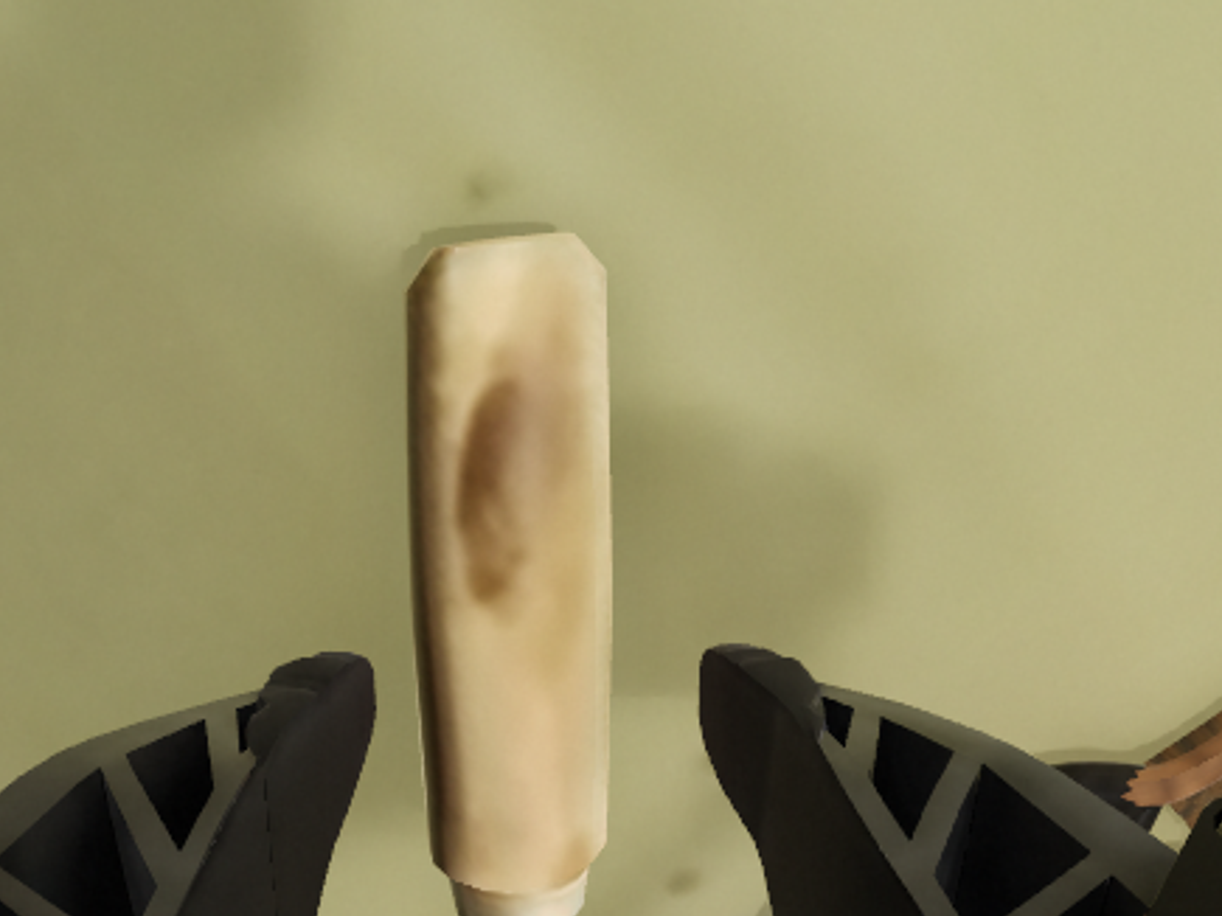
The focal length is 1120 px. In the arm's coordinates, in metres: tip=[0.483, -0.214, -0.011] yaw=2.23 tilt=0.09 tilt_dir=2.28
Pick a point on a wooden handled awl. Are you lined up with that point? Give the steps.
Wooden handled awl: at (518, 394)
Going straight down, the gripper lands at: (535, 695)
Error right in the image ~ -0.001 m
Error up in the image ~ 0.035 m
Image right, in the arm's axes = (cos(yaw), sin(yaw)) = (cos(2.23), sin(2.23)) = (-0.612, 0.790)
Image up, in the arm's axes = (-sin(yaw), cos(yaw)) = (-0.790, -0.612)
Move = error right * image right + error up * image up = -0.001 * (-0.612, 0.790) + 0.035 * (-0.790, -0.612) = (-0.027, -0.022) m
Goal = tip + move = (0.483, -0.214) + (-0.027, -0.022) = (0.456, -0.236) m
Length of the move = sqrt((-0.027)**2 + (-0.022)**2) = 0.035 m
Lined up (within 0.02 m)? 0.035 >= 0.02, so no
